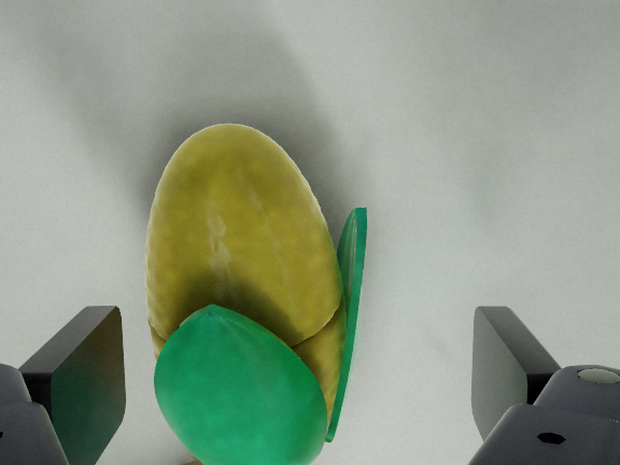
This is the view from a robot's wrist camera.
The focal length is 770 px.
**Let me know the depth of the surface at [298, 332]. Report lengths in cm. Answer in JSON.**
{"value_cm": 13.8}

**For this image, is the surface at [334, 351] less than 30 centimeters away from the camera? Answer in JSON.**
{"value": true}

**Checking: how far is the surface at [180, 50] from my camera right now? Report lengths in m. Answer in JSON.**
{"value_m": 0.148}

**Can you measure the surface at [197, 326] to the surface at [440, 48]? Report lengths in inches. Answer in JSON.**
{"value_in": 2.8}

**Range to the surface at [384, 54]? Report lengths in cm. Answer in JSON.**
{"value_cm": 14.9}

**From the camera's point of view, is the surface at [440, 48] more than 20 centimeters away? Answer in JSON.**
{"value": false}

